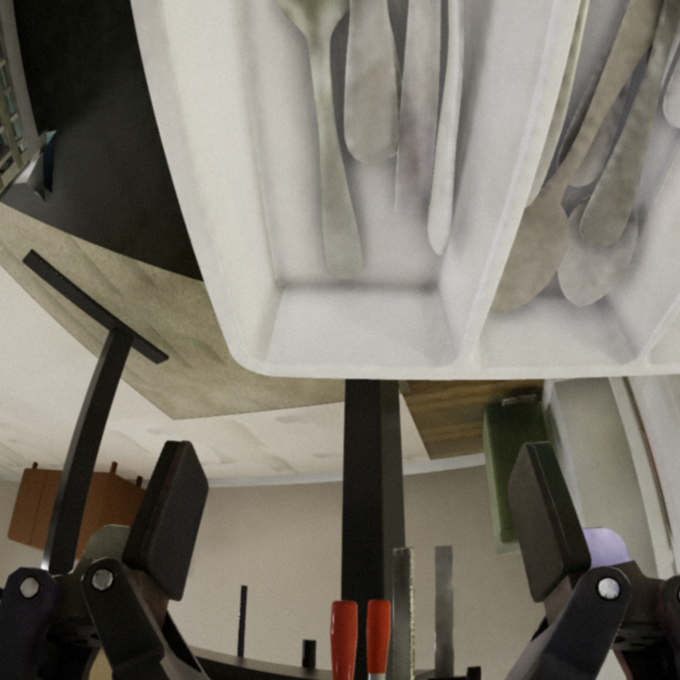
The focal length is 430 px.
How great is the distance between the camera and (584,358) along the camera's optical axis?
18.0cm

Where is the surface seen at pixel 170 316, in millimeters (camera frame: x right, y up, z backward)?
(-578, 76, -1393)

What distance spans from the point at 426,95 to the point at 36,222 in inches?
53.38

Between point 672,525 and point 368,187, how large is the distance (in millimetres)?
1534

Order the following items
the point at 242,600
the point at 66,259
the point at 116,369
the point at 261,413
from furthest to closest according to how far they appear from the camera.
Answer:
the point at 261,413 → the point at 116,369 → the point at 66,259 → the point at 242,600

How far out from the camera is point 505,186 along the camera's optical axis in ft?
0.37

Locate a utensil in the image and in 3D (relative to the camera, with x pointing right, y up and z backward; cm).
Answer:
[442, 226], at (3.7, 4.2, -15.1)

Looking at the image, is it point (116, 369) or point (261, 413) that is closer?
point (116, 369)

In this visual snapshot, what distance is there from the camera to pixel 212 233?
126mm

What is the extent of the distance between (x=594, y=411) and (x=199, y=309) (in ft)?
4.80

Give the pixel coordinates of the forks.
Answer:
[307, 3]

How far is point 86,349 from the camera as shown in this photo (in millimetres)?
1580

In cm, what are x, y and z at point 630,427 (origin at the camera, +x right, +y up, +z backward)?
(105.7, -32.9, -130.7)

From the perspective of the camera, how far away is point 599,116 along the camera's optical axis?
0.12 m

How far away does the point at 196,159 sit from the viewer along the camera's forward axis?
10.6 cm

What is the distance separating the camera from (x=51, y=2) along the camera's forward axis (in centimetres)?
9.3

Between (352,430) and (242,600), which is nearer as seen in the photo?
(352,430)

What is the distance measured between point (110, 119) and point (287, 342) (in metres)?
0.12

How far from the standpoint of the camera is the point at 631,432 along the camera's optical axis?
1293 millimetres
